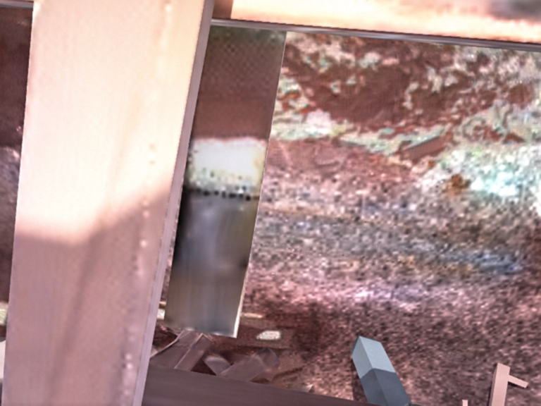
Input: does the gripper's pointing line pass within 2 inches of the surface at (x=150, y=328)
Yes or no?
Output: Yes
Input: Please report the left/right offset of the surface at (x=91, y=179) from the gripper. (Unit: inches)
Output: Left by 2.0 inches
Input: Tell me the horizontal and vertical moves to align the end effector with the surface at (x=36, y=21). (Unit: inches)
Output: Left by 2.4 inches, up by 3.1 inches
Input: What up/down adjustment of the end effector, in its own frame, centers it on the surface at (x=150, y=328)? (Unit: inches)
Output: Down by 0.4 inches
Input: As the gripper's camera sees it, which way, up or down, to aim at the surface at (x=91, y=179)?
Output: Up
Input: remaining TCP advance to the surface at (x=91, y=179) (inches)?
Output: Around 2.0 inches
